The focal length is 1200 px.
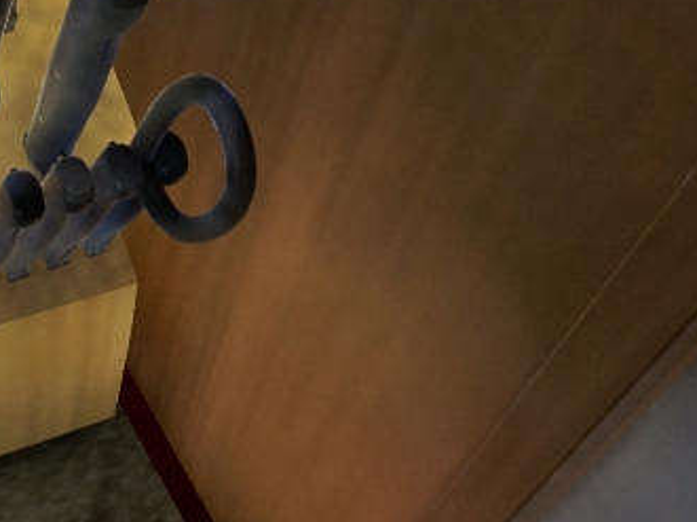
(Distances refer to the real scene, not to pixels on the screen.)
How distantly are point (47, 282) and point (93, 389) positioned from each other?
86 mm

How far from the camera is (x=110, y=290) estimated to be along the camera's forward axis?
467 mm

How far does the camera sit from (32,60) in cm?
41.1

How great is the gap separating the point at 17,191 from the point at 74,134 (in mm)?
35

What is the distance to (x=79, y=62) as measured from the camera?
334mm

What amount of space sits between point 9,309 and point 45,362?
0.142ft

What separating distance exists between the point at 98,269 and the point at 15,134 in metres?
0.080

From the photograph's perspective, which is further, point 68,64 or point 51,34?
point 51,34

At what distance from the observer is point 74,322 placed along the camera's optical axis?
0.470m

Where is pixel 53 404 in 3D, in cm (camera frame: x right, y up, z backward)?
(-12.9, -6.3, -51.7)

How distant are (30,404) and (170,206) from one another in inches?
6.99

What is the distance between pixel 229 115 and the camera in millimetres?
311

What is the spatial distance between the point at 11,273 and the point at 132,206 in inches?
2.65

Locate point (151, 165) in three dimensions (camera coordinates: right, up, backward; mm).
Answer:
(-62, 30, -373)

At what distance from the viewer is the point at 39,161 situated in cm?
39.1

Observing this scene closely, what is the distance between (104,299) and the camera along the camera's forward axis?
469 millimetres

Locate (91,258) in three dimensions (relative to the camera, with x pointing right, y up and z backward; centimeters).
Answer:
(-10.1, 0.1, -46.5)

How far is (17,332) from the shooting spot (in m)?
0.455

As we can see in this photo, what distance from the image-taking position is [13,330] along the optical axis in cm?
45.3
